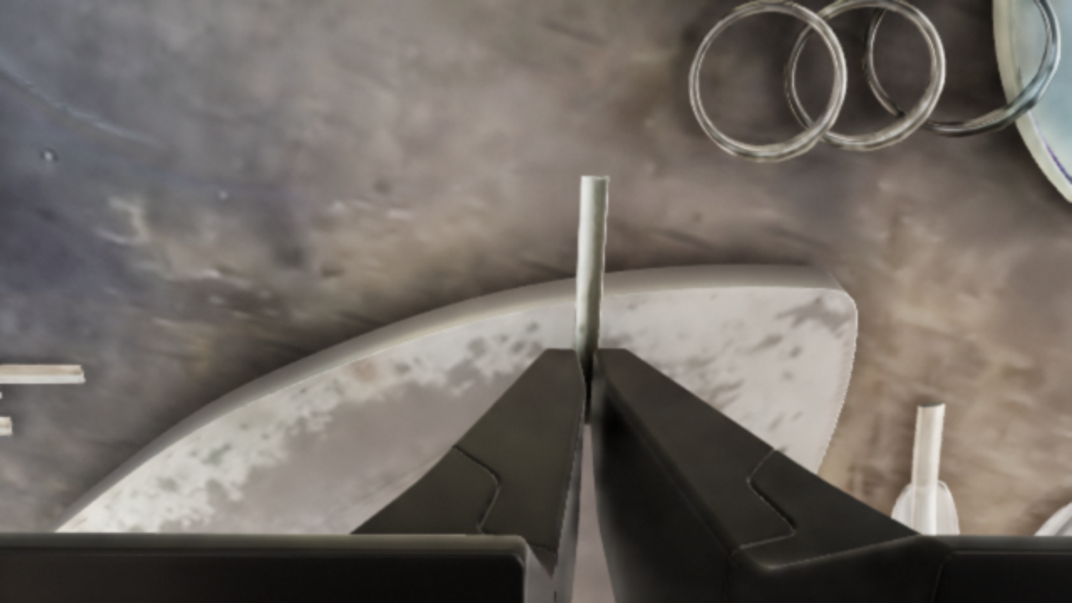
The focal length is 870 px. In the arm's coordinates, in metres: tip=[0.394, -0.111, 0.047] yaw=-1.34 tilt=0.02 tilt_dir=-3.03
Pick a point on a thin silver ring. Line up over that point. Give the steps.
Thin silver ring: pixel (1039, 81)
Where the gripper would land: (567, 311)
Gap right in the picture ≈ 0.064 m
Gap up in the picture ≈ 0.035 m
Picture right, in the arm's axes = (cos(yaw), sin(yaw)) = (cos(-1.34), sin(-1.34)) = (0.229, -0.973)
Picture up, in the arm's axes = (-sin(yaw), cos(yaw)) = (0.973, 0.229)
Move = gap right · picture right + gap up · picture up = 0.064 · (0.229, -0.973) + 0.035 · (0.973, 0.229) = (0.049, -0.054) m
Target = tip + move = (0.394, -0.111) + (0.049, -0.054) = (0.443, -0.165) m
Distance to move = √(0.049² + (-0.054)²) = 0.073 m
Lined up before the move (within 0.02 m)? 0.073 ≥ 0.02, so no
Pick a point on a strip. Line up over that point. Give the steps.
Strip: pixel (34, 374)
Where the gripper would land: (567, 311)
Gap right in the picture ≈ -0.087 m
Gap up in the picture ≈ -0.017 m
Picture right, in the arm's axes = (cos(yaw), sin(yaw)) = (cos(-1.34), sin(-1.34)) = (0.229, -0.973)
Picture up, in the arm's axes = (-sin(yaw), cos(yaw)) = (0.973, 0.229)
Move = gap right · picture right + gap up · picture up = -0.087 · (0.229, -0.973) + (-0.017) · (0.973, 0.229) = (-0.036, 0.081) m
Target = tip + move = (0.394, -0.111) + (-0.036, 0.081) = (0.358, -0.030) m
Distance to move = √((-0.036)² + 0.081²) = 0.089 m
Lined up before the move (within 0.02 m)? 0.089 ≥ 0.02, so no
